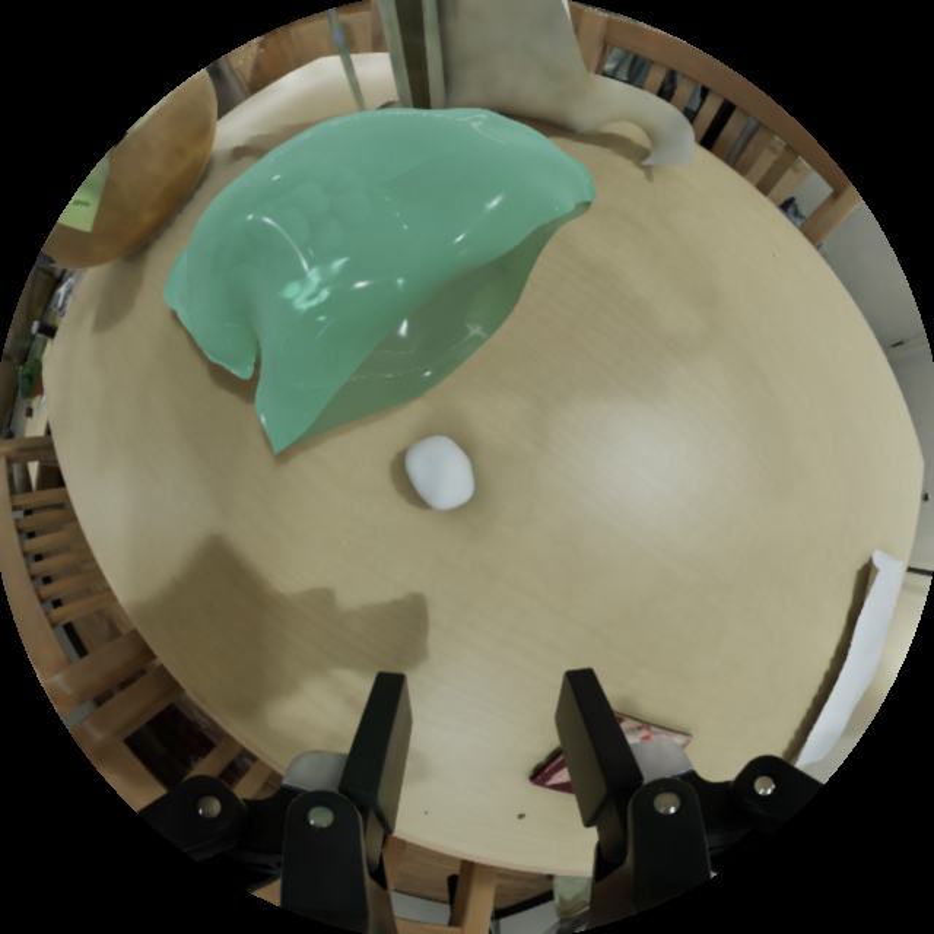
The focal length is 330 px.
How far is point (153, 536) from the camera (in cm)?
16.1
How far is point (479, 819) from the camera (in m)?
0.144
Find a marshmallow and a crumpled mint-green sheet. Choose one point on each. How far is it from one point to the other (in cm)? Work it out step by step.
Marshmallow: pixel (451, 479), depth ≈ 13.3 cm
Crumpled mint-green sheet: pixel (355, 327), depth ≈ 8.3 cm
Gap across the image ≈ 5.1 cm
Depth gap = 13.3 − 8.3 = 5.0 cm
Total distance = √(gap across the image² + depth gap²) = √(5.1² + 5.0²) = 7.1 cm
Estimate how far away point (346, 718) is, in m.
0.152
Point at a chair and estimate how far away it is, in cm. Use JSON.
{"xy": [140, 645], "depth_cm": 20.0}
